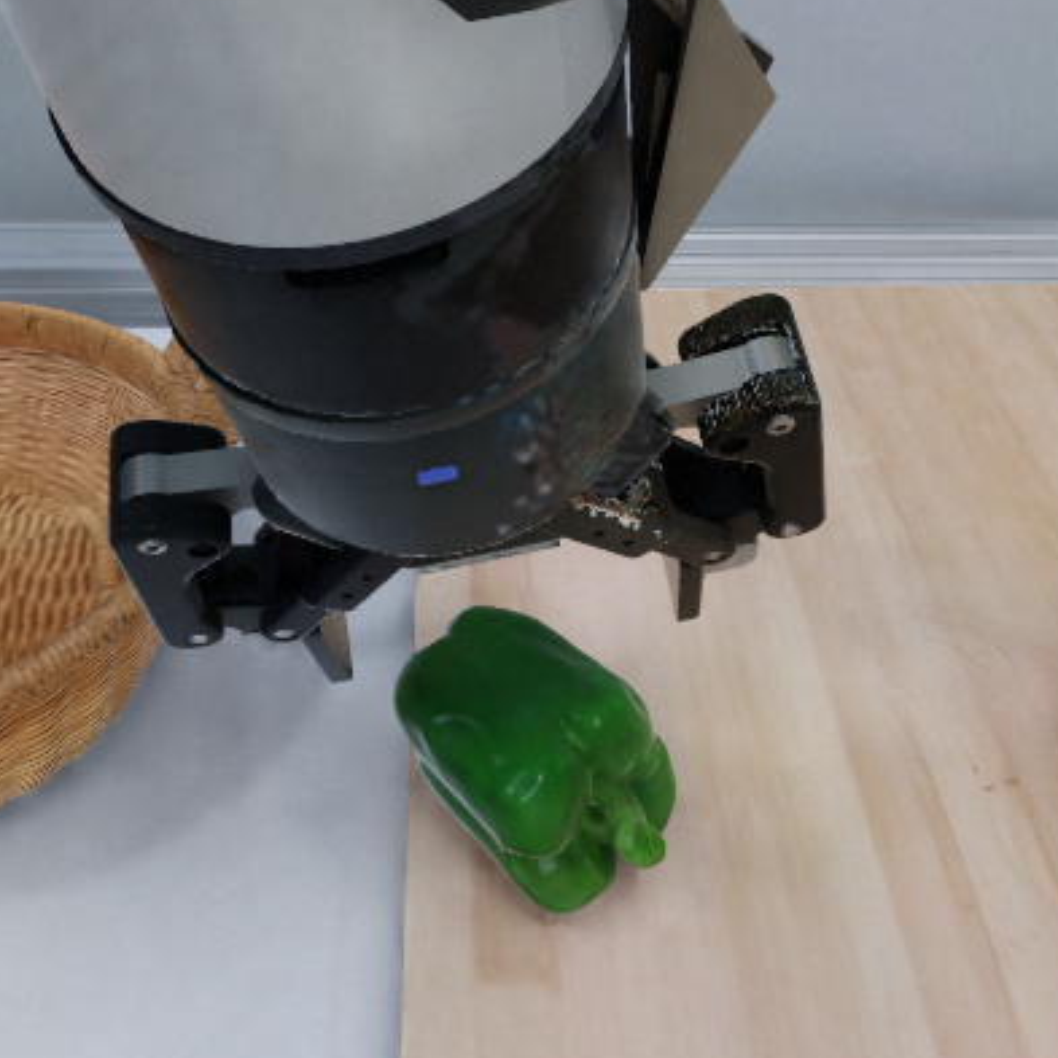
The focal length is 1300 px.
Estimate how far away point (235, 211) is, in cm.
14.5
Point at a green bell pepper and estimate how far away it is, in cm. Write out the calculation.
Location: (483, 733)
Opposite edges: (442, 638), (647, 869)
Apparent span = √((647 - 442)² + (869 - 638)²) = 309 px
Real span ≈ 8.5 cm
Depth = focal length · real span / apparent span = 1300 · 8.5 / 309 = 35.8 cm
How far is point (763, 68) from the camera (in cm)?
17.5
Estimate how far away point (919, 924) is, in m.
0.36
